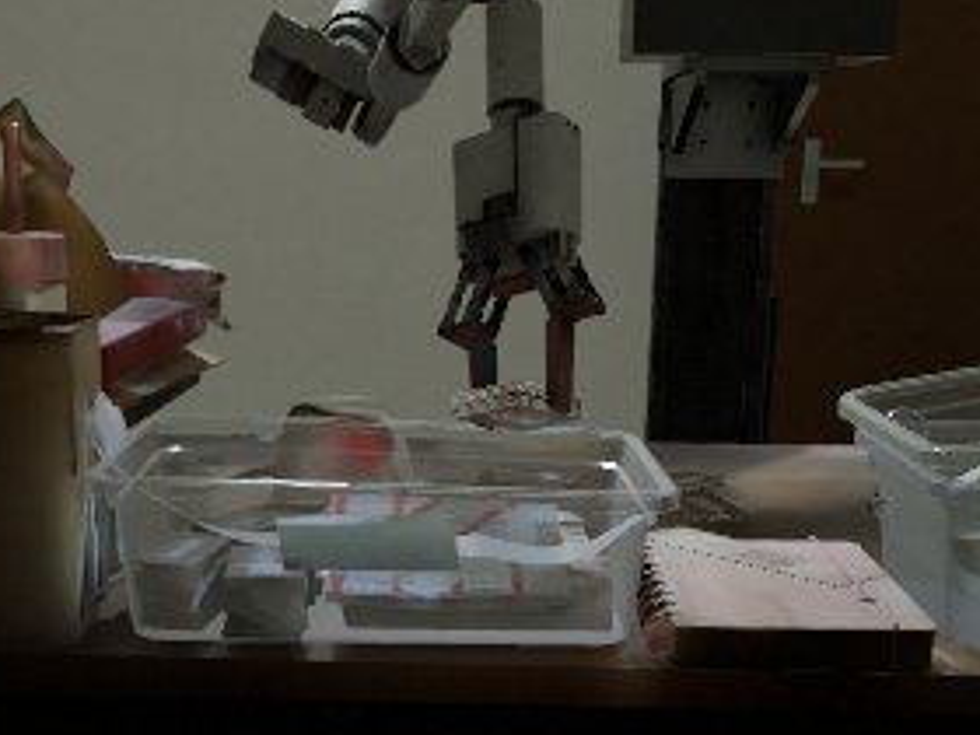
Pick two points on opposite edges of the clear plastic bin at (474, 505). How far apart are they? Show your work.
Real size ~ 32.1 cm
Edge pixels: (119, 526), (647, 535)
Apparent size = sqrt((647 - 119)**2 + (535 - 526)**2) = 528 px
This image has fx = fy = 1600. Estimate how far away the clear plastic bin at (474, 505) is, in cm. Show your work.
Depth = focal length * real size / apparent size = 1600 * 32.1 / 528 = 97.3 cm
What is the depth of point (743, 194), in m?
1.956
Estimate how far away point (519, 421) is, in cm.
106.8
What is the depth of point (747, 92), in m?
1.862
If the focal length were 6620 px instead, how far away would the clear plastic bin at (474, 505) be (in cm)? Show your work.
Depth = focal length * real size / apparent size = 6620 * 32.1 / 528 = 402.5 cm
